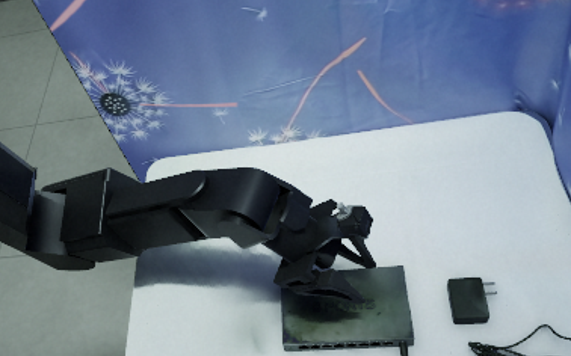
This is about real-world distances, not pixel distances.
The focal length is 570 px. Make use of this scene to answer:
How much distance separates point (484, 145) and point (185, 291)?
47.8cm

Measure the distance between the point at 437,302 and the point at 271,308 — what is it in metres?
0.210

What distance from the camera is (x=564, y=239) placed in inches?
29.78

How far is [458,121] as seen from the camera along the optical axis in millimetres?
896

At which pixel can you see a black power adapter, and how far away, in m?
(469,291), 0.708 m

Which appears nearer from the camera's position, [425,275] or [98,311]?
[425,275]

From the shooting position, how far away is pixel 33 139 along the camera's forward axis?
6.923ft

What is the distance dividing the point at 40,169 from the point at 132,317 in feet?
4.702

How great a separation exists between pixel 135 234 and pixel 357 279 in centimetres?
28.7

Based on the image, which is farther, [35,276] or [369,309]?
[35,276]

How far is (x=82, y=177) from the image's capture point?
0.731m

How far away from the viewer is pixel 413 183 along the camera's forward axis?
33.08 inches

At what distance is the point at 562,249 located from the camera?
2.454 feet

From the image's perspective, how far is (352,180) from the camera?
859 mm

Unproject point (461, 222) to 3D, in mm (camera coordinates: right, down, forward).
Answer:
(233, 61, 791)

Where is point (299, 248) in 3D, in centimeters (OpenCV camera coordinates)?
(1.5, 7.7, 62.3)

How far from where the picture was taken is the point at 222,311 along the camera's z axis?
2.486 ft

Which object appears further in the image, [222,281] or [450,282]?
[222,281]
